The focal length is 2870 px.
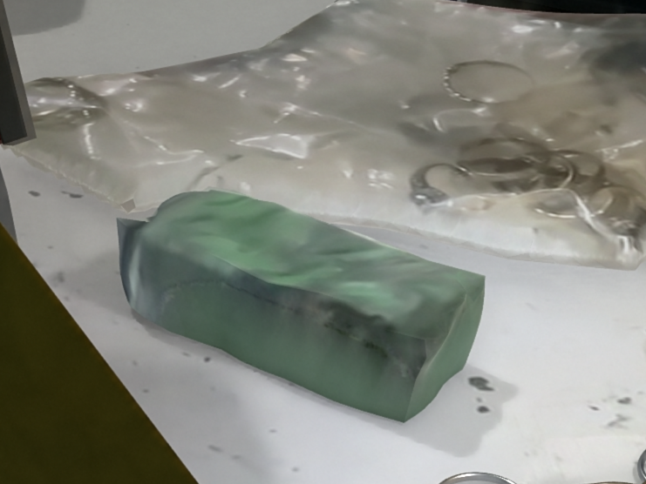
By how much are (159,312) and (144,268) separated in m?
0.011

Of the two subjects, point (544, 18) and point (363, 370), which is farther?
point (544, 18)

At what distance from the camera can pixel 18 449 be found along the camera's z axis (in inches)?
8.98

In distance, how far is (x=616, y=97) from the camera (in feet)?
2.179

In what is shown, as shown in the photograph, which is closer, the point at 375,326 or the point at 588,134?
the point at 375,326

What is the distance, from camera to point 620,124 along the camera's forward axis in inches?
25.81

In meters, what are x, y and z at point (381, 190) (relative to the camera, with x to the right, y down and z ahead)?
(0.013, -0.011, 0.629)

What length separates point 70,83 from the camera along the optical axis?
66.7cm

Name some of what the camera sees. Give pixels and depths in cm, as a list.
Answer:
- green marbled block [316,328]: 57.2 cm
- clear plastic bag [517,133]: 65.2 cm

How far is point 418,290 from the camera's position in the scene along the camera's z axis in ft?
1.879

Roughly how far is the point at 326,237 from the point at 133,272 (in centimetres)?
4.0

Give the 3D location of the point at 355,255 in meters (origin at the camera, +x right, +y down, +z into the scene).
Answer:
(0.007, 0.003, 0.583)

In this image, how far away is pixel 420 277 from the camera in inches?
22.73

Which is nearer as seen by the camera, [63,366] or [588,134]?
[63,366]

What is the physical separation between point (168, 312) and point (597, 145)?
0.377ft

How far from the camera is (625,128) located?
65.4 centimetres

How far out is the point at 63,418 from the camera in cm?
23.0
